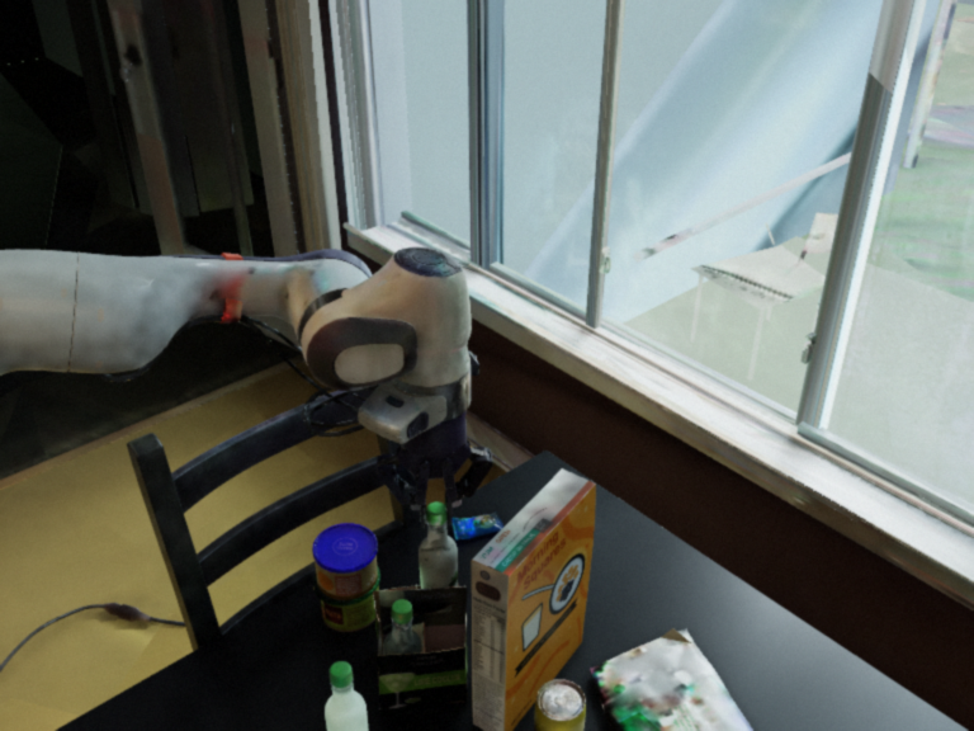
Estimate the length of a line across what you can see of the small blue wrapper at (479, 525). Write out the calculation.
Real size: about 7.9 cm
Edges: (454, 529), (502, 522)
Apparent size = sqrt((502 - 454)^2 + (529 - 522)^2) = 49 px
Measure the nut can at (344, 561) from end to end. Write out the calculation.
Real size: about 10.6 cm
Edges: (344, 522), (344, 600)
Apparent size = 600 - 522 = 78 px
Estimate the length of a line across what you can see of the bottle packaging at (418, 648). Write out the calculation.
Real size: about 11.7 cm
Edges: (378, 651), (466, 646)
Apparent size = sqrt((466 - 378)^2 + (651 - 646)^2) = 88 px
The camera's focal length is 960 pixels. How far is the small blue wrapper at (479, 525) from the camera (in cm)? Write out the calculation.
Depth = focal length * real size / apparent size = 960 * 7.9 / 49 = 154.8 cm
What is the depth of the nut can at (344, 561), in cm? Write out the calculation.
Depth = focal length * real size / apparent size = 960 * 10.6 / 78 = 130.5 cm
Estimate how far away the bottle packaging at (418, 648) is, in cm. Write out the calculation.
Depth = focal length * real size / apparent size = 960 * 11.7 / 88 = 127.6 cm
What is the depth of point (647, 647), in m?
1.299
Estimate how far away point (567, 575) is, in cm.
118.3
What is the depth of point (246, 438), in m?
1.345
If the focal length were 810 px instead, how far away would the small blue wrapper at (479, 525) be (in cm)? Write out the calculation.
Depth = focal length * real size / apparent size = 810 * 7.9 / 49 = 130.6 cm
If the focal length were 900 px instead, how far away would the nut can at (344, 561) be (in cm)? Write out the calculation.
Depth = focal length * real size / apparent size = 900 * 10.6 / 78 = 122.3 cm
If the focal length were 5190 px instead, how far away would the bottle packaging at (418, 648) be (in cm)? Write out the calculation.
Depth = focal length * real size / apparent size = 5190 * 11.7 / 88 = 690.0 cm
